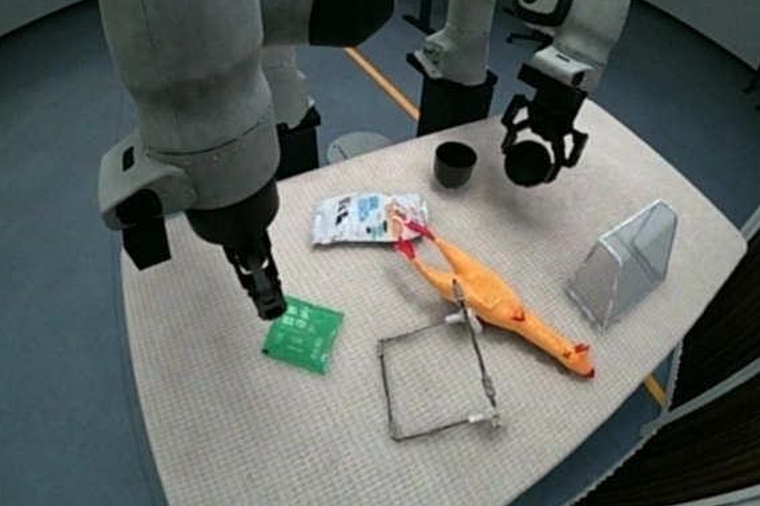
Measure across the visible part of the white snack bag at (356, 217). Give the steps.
Physical span ≈ 18.3 cm
Opposite edges: (314, 219), (426, 214)
Span in the image = √((426 - 314)² + (219 - 214)²) = 112 px
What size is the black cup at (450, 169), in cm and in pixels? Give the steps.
Physical span ≈ 9.0 cm
Opposite edges: (444, 187), (460, 142)
Span in the image = √((460 - 444)² + (187 - 142)²) = 48 px
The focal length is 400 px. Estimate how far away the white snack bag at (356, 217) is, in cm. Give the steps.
Depth = focal length · physical span / span in the image = 400 · 18.3 / 112 = 65.4 cm
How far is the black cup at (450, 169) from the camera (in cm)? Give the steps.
Depth = focal length · physical span / span in the image = 400 · 9.0 / 48 = 75.0 cm
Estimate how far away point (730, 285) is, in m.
0.940
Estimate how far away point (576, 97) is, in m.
0.478
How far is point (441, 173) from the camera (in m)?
0.688
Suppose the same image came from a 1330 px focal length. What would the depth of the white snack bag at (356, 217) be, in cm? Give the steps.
Depth = focal length · physical span / span in the image = 1330 · 18.3 / 112 = 217.3 cm
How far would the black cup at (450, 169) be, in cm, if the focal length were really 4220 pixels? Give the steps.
Depth = focal length · physical span / span in the image = 4220 · 9.0 / 48 = 791.2 cm
